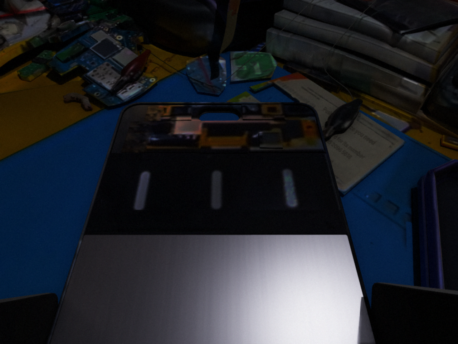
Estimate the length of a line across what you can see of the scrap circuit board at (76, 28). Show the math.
Real size ≈ 3.2 cm
Edges: (49, 42), (91, 21)
Size in pixels = sqrt((91 - 49)^2 + (42 - 21)^2) = 47 px
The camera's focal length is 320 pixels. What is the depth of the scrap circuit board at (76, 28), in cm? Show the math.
Distance = focal length * real size / size in pixels = 320 * 3.2 / 47 = 21.8 cm
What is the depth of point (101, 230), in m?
0.090
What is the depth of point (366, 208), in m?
0.141
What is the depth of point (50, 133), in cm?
17.3
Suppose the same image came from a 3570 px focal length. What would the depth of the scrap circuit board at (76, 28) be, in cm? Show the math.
Distance = focal length * real size / size in pixels = 3570 * 3.2 / 47 = 243.1 cm
